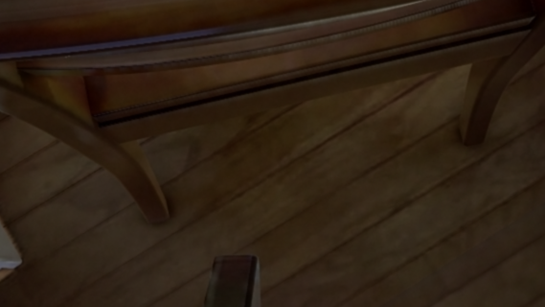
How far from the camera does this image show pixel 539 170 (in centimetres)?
112.4

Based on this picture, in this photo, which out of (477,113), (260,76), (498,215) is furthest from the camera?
(498,215)

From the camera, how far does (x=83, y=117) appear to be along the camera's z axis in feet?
2.216

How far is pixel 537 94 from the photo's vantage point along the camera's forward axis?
1.137 meters

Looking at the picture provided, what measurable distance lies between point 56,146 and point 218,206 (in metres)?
0.211

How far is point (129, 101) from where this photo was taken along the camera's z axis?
0.701m

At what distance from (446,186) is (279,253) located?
8.40 inches

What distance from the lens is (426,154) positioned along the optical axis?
3.714 ft

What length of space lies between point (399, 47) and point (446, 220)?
1.505 feet

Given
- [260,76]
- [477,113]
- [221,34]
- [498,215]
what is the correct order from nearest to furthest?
[221,34], [260,76], [477,113], [498,215]

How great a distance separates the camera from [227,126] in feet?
3.760

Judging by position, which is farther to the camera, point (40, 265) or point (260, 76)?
point (40, 265)

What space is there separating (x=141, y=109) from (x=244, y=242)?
43.9 cm

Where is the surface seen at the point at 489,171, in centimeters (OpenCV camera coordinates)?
(25.7, 2.1, 112.6)

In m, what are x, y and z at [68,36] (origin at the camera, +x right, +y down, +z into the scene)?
(-0.041, -0.023, 0.193)

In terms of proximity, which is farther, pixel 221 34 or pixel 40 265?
pixel 40 265

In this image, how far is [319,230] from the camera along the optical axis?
3.688 ft

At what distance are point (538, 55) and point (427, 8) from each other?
667 mm

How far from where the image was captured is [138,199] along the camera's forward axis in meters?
1.038

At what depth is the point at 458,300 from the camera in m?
1.106

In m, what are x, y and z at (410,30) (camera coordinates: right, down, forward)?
(0.101, -0.091, 0.702)

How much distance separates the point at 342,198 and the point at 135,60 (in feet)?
2.090
